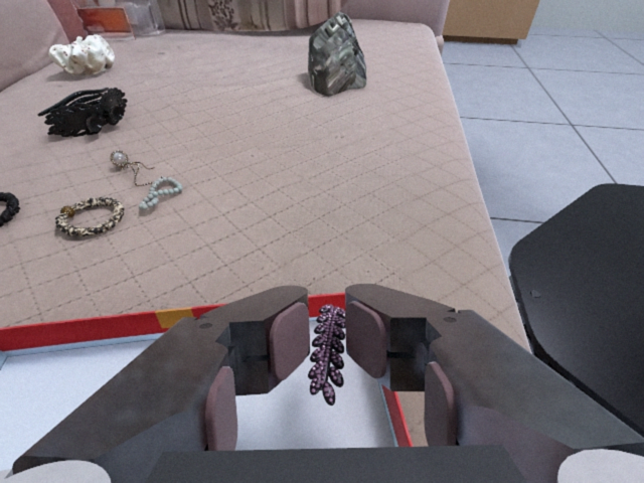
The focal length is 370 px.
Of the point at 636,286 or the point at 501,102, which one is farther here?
the point at 501,102

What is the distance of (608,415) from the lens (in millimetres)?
84

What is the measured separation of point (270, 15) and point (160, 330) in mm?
765

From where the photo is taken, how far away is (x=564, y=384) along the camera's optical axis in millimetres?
96

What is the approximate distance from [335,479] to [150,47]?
34.26 inches

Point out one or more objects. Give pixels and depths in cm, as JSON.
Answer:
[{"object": "black cream hair tie", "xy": [103, 201], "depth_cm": 38.4}, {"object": "white scrunchie", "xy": [71, 56], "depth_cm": 58.7}, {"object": "pearl jewelry", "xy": [118, 157], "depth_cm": 42.6}, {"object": "dark purple rhinestone barrette", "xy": [317, 373], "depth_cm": 17.6}]

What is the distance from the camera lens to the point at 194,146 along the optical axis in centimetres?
48.3

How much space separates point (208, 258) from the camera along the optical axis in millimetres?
340

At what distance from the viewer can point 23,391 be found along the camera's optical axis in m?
0.24

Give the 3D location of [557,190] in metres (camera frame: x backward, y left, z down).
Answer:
(-1.077, -0.695, -0.150)

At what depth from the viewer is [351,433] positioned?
0.728 feet

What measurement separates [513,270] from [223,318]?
0.48 meters

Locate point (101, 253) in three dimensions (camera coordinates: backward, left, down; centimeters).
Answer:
(-34.0, 20.6, 1.1)

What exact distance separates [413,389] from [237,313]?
3.16 inches

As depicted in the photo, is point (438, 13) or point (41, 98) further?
point (438, 13)

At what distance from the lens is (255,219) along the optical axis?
0.38 m

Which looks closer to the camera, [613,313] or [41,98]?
[613,313]

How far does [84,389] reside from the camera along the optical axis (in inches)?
9.48
